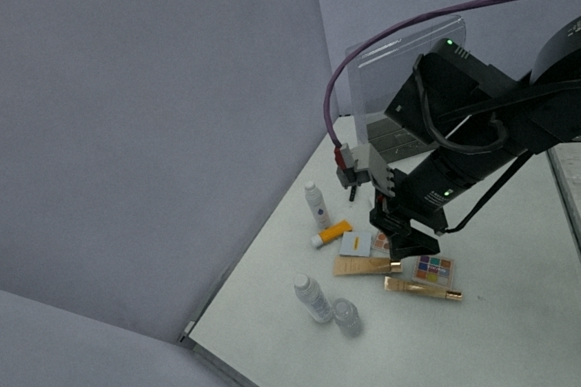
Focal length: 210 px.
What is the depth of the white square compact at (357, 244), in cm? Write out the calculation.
Real size ≈ 7.2 cm
Opposite edges: (341, 244), (370, 245)
Size in the image = √((370 - 341)² + (245 - 244)²) = 29 px
Distance from the camera = focal length · real size / size in the image = 210 · 7.2 / 29 = 52.1 cm
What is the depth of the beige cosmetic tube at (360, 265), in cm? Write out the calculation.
Real size ≈ 13.0 cm
Opposite edges: (334, 265), (390, 265)
Size in the image = 390 - 334 = 56 px
Distance from the camera = focal length · real size / size in the image = 210 · 13.0 / 56 = 48.8 cm
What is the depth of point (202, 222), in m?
0.532
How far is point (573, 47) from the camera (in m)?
0.124
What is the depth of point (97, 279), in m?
0.372
